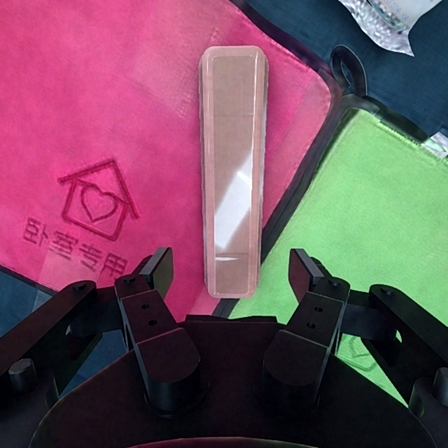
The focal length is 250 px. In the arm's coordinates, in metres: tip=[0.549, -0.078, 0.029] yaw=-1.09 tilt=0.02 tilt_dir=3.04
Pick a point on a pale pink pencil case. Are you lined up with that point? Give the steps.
Pale pink pencil case: at (234, 267)
Where the gripper would land: (231, 234)
Gap right in the image: about 0.003 m
Gap up in the image: about -0.030 m
Image right, in the arm's axes = (cos(yaw), sin(yaw)) = (cos(-1.09), sin(-1.09)) = (0.462, -0.887)
Image up, in the arm's axes = (-sin(yaw), cos(yaw)) = (0.887, 0.462)
Move = gap right * image right + gap up * image up = 0.003 * (0.462, -0.887) + (-0.030) * (0.887, 0.462) = (-0.025, -0.017) m
Target = tip + move = (0.549, -0.078) + (-0.025, -0.017) = (0.524, -0.095) m
Length of the move = sqrt((-0.025)^2 + (-0.017)^2) = 0.030 m
Lined up (within 0.02 m)? 0.030 >= 0.02, so no
